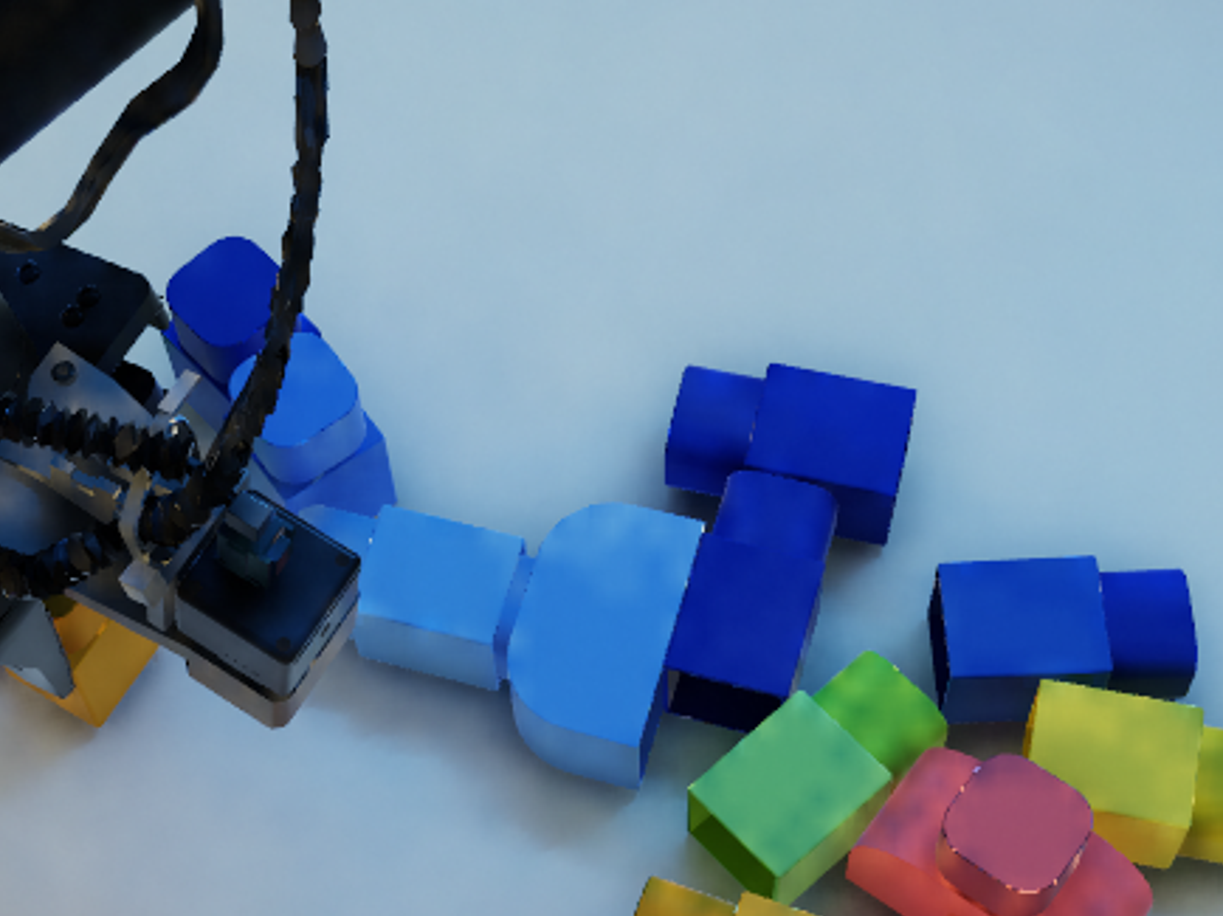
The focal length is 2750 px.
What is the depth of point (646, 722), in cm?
69.4
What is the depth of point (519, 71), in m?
0.787
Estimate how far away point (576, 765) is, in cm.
68.6
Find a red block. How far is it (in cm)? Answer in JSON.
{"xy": [1007, 821], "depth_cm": 61.3}
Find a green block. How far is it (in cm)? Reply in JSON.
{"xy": [855, 728], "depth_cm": 65.7}
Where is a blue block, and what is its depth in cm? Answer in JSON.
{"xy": [1100, 627], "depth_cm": 65.8}
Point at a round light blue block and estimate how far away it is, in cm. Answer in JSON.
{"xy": [612, 570], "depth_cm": 68.2}
